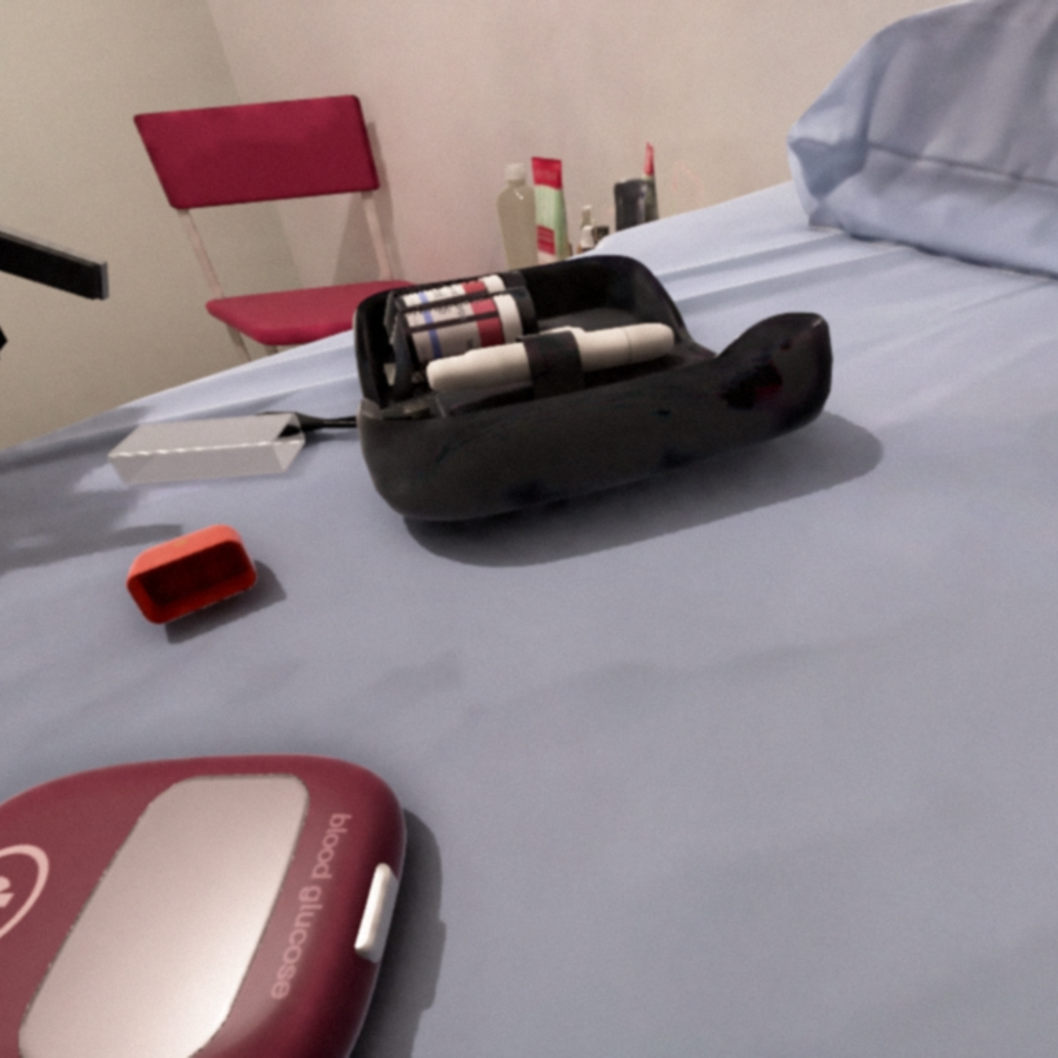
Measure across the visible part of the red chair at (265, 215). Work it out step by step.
True size ≈ 49.5 cm
Edge pixels: (188, 240), (378, 179)
Apparent size = √((378 − 188)² + (240 − 179)²) = 200 px
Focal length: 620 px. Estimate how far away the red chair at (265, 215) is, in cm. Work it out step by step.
Distance = focal length × true size / apparent size = 620 × 49.5 / 200 = 153.4 cm
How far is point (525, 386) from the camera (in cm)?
26.4
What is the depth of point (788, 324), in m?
0.213
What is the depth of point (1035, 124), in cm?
34.6
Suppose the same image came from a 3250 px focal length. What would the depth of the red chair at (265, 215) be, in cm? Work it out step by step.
Distance = focal length × true size / apparent size = 3250 × 49.5 / 200 = 804.4 cm
